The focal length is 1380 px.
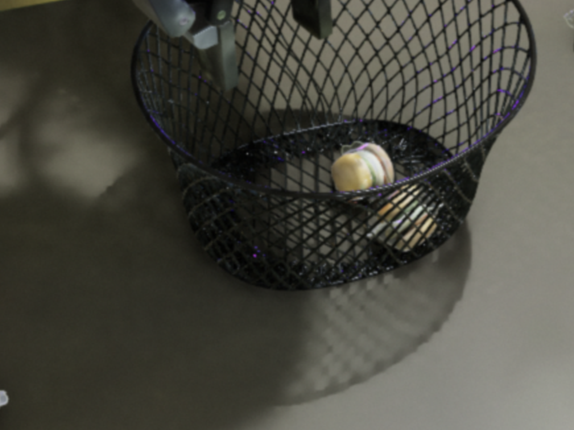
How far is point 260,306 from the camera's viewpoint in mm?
695

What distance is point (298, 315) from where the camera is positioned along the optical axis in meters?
0.691

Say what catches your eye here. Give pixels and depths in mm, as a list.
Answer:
- black mesh basket [479, 153]: 648 mm

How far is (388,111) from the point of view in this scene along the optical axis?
2.589 feet

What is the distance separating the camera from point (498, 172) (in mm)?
758

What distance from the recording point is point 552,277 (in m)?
0.709

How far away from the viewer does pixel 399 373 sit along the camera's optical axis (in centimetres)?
66.8

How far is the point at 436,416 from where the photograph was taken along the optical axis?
2.141 ft

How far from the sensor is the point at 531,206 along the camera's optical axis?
0.741 m

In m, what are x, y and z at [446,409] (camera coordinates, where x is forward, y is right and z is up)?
(0.655, 0.074, -0.091)

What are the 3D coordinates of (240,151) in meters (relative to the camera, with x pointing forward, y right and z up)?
(0.768, -0.026, 0.036)
